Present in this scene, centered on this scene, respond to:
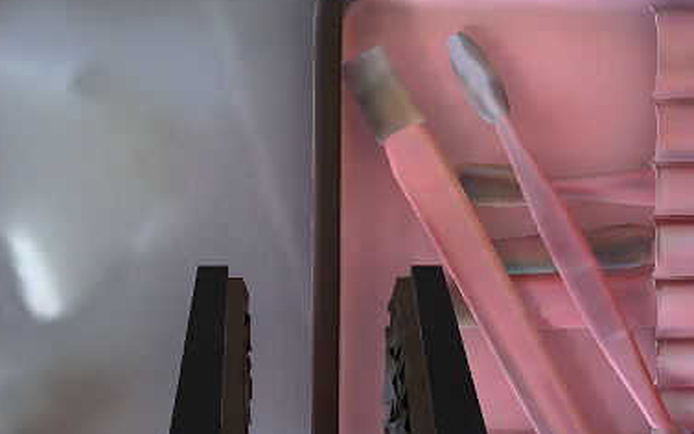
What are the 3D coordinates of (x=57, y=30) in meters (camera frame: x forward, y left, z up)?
(0.187, 0.049, 0.032)

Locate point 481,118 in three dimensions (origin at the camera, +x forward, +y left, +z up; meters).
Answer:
(0.188, -0.022, 0.016)

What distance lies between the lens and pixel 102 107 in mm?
187

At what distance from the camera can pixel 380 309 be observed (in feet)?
0.606

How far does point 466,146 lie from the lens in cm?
18.7

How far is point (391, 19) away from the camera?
0.617ft

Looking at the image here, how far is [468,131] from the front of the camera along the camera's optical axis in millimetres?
188

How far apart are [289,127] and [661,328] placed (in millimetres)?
69

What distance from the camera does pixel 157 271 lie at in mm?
186

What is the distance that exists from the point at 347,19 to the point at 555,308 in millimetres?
59

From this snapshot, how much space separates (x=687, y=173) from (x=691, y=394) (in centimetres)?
3.6

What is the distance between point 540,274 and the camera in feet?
0.609

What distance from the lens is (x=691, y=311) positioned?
0.605 ft

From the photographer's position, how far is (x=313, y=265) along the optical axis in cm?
17.7

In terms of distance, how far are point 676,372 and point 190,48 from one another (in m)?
0.096

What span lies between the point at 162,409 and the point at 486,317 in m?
0.056

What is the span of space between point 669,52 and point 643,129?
0.013 meters

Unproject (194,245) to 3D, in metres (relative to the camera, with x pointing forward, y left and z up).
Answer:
(0.187, 0.026, -0.005)
